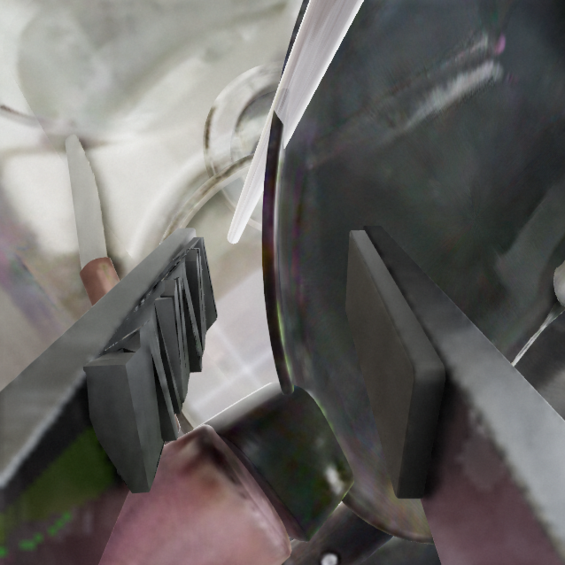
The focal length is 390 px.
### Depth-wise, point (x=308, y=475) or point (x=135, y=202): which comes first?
Point (x=308, y=475)

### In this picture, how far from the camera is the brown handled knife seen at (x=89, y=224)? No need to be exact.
19 cm

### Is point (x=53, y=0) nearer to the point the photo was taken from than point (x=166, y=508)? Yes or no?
No

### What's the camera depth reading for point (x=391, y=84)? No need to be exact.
14 cm

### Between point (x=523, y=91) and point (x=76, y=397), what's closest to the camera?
Point (x=76, y=397)

